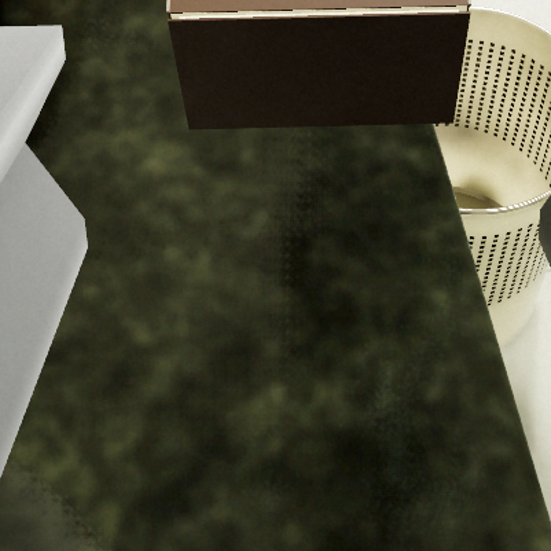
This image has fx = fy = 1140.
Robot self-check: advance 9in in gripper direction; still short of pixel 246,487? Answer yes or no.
no
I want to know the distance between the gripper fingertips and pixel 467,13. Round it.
Roughly 1in.
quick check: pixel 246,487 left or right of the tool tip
Confirmed: left.
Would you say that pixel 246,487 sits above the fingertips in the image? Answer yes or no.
No.
